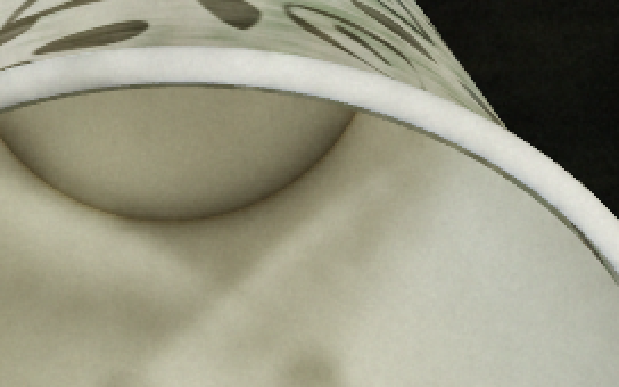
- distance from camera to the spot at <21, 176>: 221 millimetres
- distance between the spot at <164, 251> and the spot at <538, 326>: 79 millimetres
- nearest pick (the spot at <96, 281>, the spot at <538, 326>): The spot at <538, 326>
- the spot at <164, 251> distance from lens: 225 millimetres
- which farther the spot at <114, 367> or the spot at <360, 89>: The spot at <114, 367>
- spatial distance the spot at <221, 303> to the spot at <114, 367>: 21 millimetres
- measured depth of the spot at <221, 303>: 214 millimetres
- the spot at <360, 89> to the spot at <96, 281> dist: 116 millimetres
